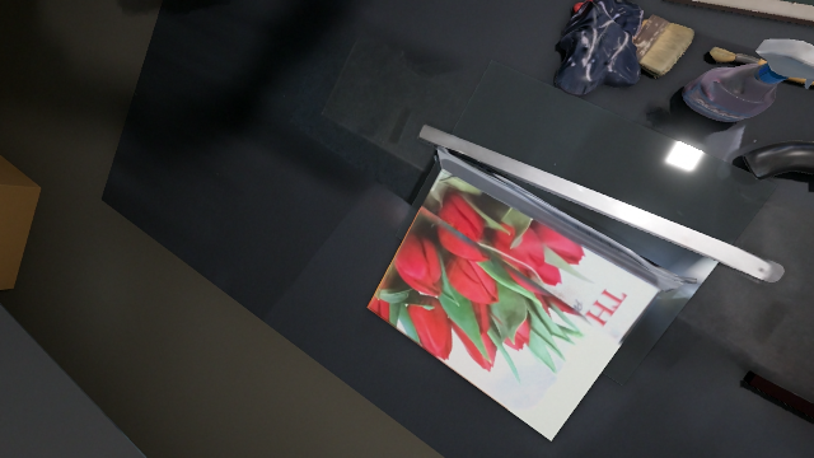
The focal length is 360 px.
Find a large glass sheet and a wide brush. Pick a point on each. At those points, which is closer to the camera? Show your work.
Large glass sheet: at (564, 129), depth ≈ 65.0 cm
Wide brush: at (655, 57), depth ≈ 58.7 cm
Compare the depths: 58.7 < 65.0
Closer to the camera: wide brush
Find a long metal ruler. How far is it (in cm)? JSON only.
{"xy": [772, 270], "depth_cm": 55.0}
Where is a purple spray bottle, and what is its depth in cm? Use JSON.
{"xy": [737, 89], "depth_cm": 48.0}
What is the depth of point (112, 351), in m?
1.107
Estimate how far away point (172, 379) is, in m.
1.018
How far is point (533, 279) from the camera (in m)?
0.664
